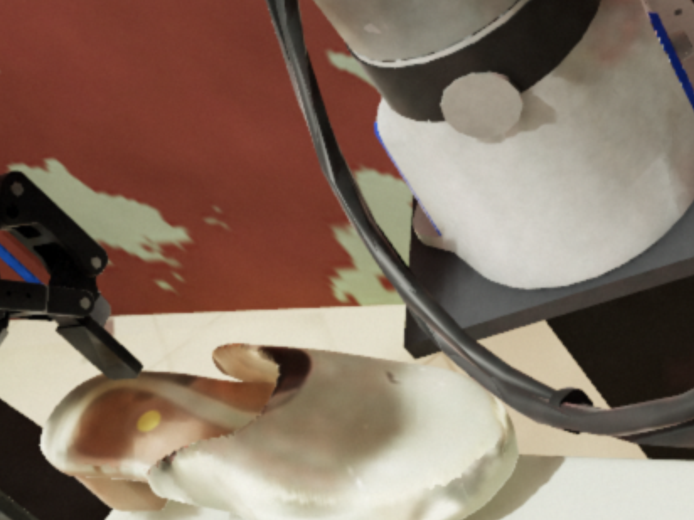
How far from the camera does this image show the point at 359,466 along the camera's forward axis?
503 mm

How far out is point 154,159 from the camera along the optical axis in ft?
6.352

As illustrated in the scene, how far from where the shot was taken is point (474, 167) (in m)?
0.504

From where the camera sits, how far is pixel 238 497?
53.5 centimetres

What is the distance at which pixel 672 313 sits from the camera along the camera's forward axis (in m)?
0.627

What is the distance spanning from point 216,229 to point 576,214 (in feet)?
5.221

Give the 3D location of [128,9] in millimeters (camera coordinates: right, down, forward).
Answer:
(-301, -350, 1625)

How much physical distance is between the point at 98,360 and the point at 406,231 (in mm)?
1340

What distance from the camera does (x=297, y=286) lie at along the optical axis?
7.017ft

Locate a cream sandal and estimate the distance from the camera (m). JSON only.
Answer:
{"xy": [263, 433], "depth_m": 0.525}

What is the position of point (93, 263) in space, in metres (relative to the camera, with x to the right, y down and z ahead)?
(-0.110, 0.002, 0.507)

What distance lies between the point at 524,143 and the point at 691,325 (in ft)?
0.687

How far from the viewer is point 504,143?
488 mm

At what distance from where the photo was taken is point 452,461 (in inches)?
19.33

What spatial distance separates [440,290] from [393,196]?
3.938ft
